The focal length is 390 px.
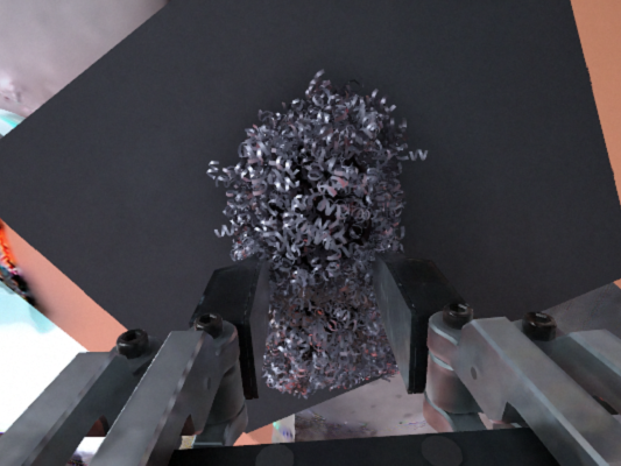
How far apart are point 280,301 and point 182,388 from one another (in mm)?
77

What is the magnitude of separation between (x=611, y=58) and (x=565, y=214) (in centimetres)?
5.9

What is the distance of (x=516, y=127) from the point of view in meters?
0.14

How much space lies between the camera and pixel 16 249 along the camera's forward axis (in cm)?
16.4

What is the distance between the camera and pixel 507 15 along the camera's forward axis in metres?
0.13

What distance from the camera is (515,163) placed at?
15.1cm

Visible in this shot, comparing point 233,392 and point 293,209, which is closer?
point 233,392

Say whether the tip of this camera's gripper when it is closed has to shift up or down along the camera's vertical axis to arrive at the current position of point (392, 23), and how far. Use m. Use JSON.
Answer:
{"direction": "up", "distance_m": 0.074}

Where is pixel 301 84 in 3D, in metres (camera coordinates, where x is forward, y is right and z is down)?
(0.134, -0.003, -0.051)

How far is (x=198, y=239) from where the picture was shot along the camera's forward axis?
6.44 inches

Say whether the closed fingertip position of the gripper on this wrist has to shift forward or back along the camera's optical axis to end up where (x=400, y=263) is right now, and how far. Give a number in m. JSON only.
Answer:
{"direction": "back", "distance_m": 0.036}

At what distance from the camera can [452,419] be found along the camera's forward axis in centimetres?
7.3

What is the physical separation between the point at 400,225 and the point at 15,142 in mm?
150

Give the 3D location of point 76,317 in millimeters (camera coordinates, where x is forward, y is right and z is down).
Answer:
(183, -111, 40)

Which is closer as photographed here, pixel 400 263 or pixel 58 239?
pixel 400 263

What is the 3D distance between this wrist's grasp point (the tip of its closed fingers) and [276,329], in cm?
3.0

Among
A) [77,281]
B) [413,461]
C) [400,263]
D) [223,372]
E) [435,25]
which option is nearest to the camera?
[413,461]

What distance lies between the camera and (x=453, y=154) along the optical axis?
148 mm

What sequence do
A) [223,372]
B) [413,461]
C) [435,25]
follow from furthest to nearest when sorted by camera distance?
[435,25]
[223,372]
[413,461]

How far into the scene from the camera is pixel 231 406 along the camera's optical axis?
7.4 cm

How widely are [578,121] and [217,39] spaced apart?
5.15 inches

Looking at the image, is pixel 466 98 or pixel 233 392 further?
pixel 466 98

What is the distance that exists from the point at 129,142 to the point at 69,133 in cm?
2.2

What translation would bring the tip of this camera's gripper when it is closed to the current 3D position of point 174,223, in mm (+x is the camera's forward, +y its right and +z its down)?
(20, -59, -11)

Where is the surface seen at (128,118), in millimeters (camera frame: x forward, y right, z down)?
(138, -65, -41)

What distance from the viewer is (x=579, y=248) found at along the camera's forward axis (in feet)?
0.56

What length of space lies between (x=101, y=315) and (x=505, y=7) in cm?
20.3
